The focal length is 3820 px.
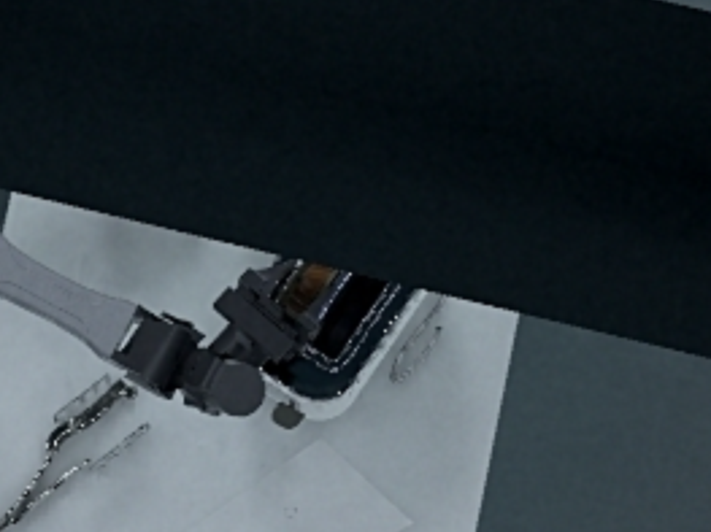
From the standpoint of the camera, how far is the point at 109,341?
4033 mm

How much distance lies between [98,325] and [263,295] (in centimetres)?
17.9

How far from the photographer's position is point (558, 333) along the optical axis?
5.177 m

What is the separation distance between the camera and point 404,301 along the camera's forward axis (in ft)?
13.744

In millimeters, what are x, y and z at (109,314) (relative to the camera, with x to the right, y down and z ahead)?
(-260, 52, 4037)

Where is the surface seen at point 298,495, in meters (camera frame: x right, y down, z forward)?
(-0.065, 0.261, 4.339)

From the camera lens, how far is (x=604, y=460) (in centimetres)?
515.0

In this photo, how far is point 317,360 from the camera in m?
4.175

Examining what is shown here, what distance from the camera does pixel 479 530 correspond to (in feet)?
16.843

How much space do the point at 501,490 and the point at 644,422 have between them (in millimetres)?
214

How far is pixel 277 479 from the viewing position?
4341mm

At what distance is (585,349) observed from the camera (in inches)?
203.70

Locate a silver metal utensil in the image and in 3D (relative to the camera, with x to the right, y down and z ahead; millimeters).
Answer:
[63, 436], at (-331, 193, 4329)

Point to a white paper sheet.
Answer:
(301,500)
